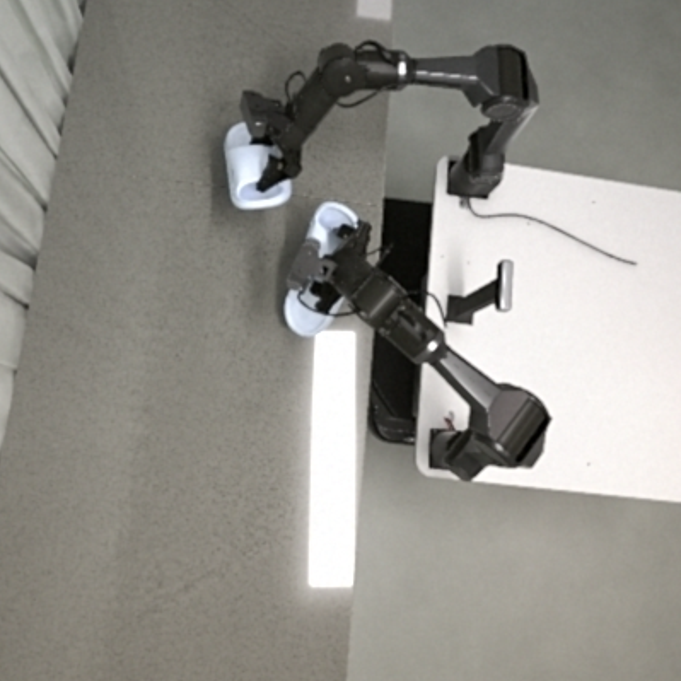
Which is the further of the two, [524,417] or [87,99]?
[87,99]

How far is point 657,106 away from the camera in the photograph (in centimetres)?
235.8

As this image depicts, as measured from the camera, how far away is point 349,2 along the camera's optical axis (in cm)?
125.6

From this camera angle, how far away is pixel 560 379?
1329 mm

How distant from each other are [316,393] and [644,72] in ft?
6.707

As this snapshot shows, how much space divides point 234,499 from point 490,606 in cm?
124.4

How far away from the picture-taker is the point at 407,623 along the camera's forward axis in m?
1.948

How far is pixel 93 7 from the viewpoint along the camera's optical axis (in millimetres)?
1164

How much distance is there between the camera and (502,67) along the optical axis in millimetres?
923

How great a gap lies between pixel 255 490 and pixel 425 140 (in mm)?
1516

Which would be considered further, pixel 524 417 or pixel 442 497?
pixel 442 497

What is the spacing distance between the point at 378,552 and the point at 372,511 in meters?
0.122

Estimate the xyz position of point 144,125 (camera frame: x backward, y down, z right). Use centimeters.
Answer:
(-115.0, -40.5, -37.0)

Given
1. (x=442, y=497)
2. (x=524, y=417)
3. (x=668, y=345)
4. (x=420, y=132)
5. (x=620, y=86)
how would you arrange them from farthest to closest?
(x=620, y=86) > (x=420, y=132) > (x=442, y=497) > (x=668, y=345) > (x=524, y=417)

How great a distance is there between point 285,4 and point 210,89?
0.245 meters

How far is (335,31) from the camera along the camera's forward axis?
124.2cm

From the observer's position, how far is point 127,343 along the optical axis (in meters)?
1.092

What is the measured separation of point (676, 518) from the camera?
214.2cm

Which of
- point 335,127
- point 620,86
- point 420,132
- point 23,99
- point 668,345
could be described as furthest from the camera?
point 620,86

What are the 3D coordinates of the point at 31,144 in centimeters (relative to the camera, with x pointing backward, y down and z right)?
(-101.5, -32.7, -51.6)

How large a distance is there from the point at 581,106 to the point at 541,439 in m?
1.845

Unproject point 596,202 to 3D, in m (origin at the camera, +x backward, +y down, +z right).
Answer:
(-1.401, -0.308, 0.569)

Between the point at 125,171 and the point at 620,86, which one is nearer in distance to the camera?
the point at 125,171
